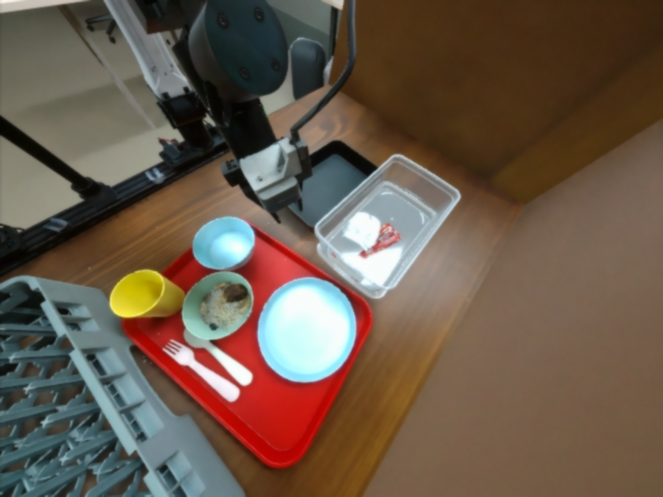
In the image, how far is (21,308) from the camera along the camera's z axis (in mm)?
334

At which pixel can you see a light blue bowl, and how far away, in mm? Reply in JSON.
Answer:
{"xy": [229, 233], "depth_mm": 466}

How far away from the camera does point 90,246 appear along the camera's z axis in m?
0.433

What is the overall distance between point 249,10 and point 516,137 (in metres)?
0.682

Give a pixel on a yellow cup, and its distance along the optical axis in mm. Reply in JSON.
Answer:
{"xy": [142, 292], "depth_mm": 363}

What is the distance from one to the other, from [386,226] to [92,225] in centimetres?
68.5

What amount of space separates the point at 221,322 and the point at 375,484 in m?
0.364

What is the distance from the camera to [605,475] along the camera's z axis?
14.3cm

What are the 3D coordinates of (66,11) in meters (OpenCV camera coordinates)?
(-1.403, -1.255, 1.054)

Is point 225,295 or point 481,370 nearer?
point 481,370

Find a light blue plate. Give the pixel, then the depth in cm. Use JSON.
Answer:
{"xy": [315, 332], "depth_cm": 39.4}

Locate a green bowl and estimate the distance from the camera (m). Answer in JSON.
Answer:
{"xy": [209, 282], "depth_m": 0.388}

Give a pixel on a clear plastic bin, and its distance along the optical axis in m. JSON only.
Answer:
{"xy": [395, 185], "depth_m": 0.549}

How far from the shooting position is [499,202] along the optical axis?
60.0cm

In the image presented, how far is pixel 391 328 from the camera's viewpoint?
0.417 m

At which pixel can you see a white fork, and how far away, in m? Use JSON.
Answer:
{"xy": [222, 385], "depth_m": 0.342}

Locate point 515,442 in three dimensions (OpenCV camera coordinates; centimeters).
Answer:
(18.5, 19.6, 20.0)

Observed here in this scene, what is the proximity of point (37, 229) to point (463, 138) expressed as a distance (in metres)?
1.076

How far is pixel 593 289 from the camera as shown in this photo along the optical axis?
0.248 metres

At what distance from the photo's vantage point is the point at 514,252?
46.2 centimetres

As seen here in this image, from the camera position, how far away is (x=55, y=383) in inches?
10.94

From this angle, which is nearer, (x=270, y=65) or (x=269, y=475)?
(x=270, y=65)

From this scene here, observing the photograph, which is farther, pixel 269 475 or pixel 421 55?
pixel 421 55
